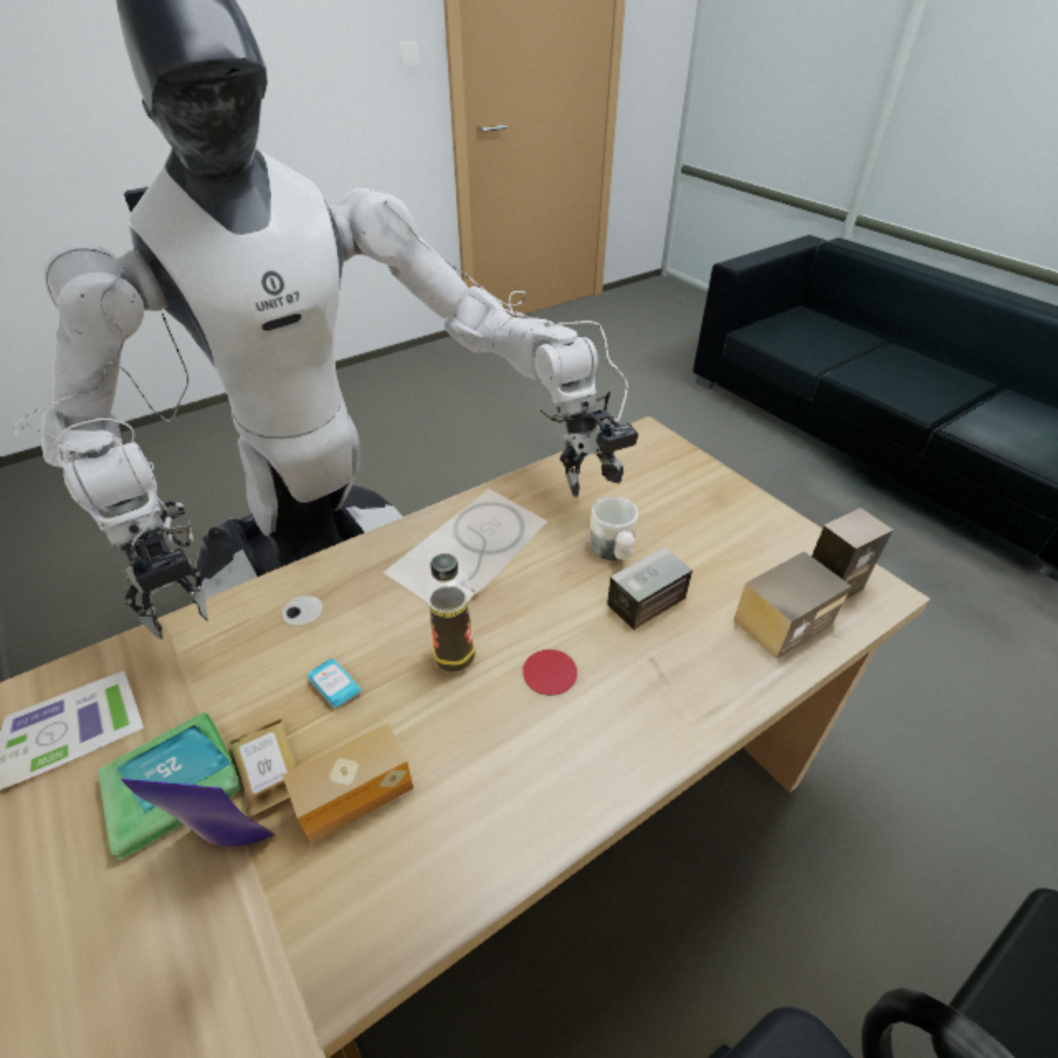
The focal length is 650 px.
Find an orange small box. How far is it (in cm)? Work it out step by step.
Pixel: (343, 784)
Opposite edges: (332, 750), (364, 814)
Size in pixels = √((364 - 332)² + (814 - 750)²) = 72 px
True size ≈ 10.1 cm
Distance = focal length × true size / size in pixels = 650 × 10.1 / 72 = 91.2 cm
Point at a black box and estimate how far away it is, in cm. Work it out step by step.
Pixel: (648, 584)
Opposite edges: (611, 609), (685, 565)
Size in pixels = √((685 - 611)² + (609 - 565)²) = 86 px
True size ≈ 15.6 cm
Distance = focal length × true size / size in pixels = 650 × 15.6 / 86 = 117.9 cm
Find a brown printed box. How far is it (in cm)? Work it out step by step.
Pixel: (802, 614)
Opposite edges: (744, 631), (836, 574)
Size in pixels = √((836 - 744)² + (631 - 574)²) = 108 px
True size ≈ 18.4 cm
Distance = focal length × true size / size in pixels = 650 × 18.4 / 108 = 110.7 cm
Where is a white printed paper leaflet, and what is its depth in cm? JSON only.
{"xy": [45, 736], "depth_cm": 100.0}
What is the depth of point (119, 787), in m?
0.913
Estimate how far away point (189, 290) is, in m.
1.028
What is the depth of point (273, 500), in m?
1.481
